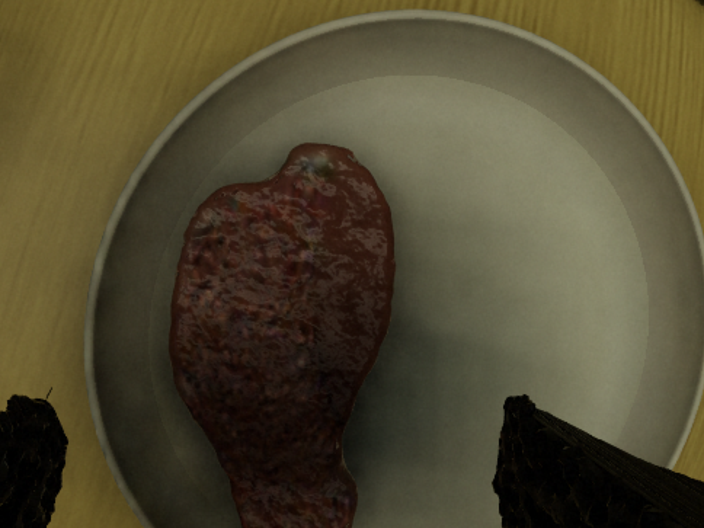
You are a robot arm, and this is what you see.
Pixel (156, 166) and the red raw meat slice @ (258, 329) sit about 2.3 inches from each other.
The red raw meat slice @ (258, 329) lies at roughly 6.5 inches from the camera.
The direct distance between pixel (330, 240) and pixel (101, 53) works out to 4.4 inches.
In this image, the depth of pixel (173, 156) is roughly 6.2 inches.
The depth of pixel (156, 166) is 6.0 inches.
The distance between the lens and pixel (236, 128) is 6.6 inches.
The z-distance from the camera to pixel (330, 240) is 6.6 inches.
